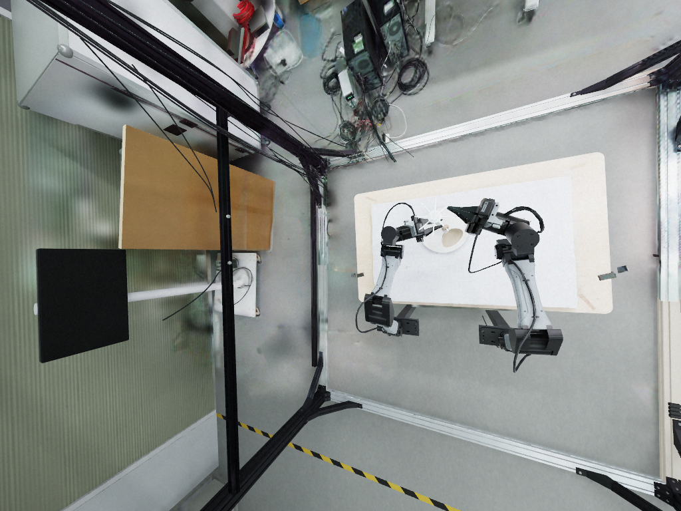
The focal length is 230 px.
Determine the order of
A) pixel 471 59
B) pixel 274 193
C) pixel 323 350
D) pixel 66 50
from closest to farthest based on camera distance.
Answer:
pixel 66 50
pixel 471 59
pixel 323 350
pixel 274 193

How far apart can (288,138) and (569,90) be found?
174.3 cm

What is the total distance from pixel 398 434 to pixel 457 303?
4.709ft

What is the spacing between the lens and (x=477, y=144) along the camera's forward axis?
154.9cm

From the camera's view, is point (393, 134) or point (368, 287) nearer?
point (368, 287)

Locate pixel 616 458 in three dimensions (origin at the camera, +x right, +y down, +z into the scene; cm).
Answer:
(154.2, 113.3, 127.7)

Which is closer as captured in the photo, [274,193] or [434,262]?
[434,262]

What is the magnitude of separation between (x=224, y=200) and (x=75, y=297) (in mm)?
1043

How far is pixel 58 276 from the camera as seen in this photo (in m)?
1.246

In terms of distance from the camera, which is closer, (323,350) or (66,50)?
(66,50)

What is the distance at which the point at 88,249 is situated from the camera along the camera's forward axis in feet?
4.439

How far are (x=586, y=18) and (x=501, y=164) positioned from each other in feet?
2.812

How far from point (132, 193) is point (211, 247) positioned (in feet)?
1.928

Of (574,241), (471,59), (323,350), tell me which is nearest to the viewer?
(574,241)

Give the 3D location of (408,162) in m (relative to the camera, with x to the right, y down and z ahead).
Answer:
(0.522, -0.716, 1.749)

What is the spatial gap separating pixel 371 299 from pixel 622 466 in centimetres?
184.4

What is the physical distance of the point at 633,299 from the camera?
1238 millimetres

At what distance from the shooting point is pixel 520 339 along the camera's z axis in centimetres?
57.6

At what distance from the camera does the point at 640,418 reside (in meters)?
1.233

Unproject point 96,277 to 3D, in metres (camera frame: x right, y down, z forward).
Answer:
(-1.471, 0.130, 1.378)

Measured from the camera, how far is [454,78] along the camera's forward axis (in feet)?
5.259

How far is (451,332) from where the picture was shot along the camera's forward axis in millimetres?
1634

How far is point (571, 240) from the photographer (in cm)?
87.1
